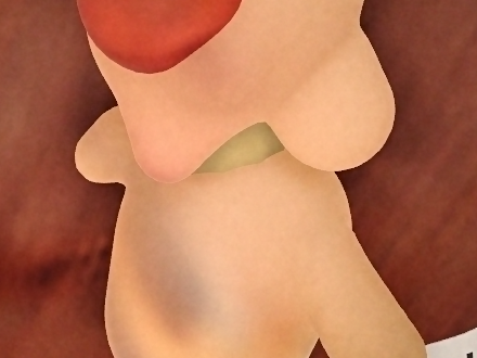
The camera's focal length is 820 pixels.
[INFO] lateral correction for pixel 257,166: 0.2 centimetres to the right
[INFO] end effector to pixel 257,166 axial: 0.7 centimetres
